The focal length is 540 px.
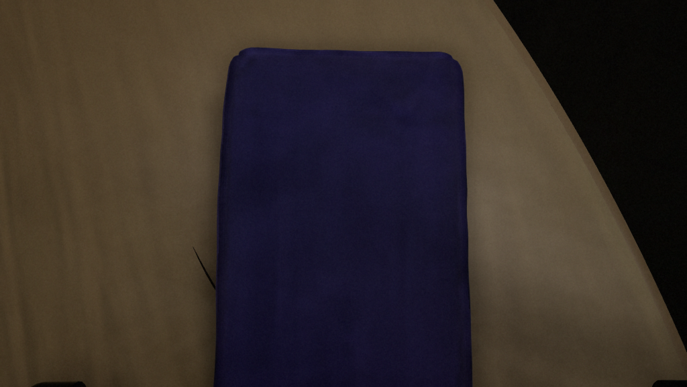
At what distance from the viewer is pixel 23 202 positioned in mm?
136

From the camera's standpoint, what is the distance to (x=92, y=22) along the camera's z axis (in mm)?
143

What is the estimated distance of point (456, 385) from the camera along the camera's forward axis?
0.102 meters

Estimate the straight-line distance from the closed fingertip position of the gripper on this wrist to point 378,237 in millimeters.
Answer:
24

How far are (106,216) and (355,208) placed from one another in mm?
68

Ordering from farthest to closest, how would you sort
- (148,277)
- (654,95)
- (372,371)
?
(654,95)
(148,277)
(372,371)

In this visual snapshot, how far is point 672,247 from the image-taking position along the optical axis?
0.863 meters

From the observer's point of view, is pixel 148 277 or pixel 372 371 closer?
pixel 372 371

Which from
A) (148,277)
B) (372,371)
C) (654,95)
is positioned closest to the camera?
(372,371)

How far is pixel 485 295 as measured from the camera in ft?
0.439

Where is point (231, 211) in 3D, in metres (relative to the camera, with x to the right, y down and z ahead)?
(-0.022, 0.004, 0.107)

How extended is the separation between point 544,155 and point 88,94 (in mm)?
118

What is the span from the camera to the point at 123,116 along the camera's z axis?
13.9cm

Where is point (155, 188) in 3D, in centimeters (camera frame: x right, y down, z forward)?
(-4.7, -0.1, 13.7)

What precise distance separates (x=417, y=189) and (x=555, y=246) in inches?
1.95

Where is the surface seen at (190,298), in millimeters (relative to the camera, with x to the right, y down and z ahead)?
(-37, 26, 133)

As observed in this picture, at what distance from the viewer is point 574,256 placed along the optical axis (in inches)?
5.34

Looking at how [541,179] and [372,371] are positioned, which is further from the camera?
[541,179]

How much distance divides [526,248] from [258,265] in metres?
0.069

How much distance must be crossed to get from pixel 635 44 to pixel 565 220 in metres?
0.922

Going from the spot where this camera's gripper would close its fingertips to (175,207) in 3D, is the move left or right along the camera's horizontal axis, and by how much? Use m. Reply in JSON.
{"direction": "left", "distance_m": 0.046}

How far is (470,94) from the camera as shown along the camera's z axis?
14.2 cm

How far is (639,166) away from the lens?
881 millimetres

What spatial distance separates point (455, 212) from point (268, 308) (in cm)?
4.1

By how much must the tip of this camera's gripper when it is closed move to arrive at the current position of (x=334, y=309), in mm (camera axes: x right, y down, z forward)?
(-6, -9, 6)

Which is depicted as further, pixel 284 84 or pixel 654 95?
pixel 654 95
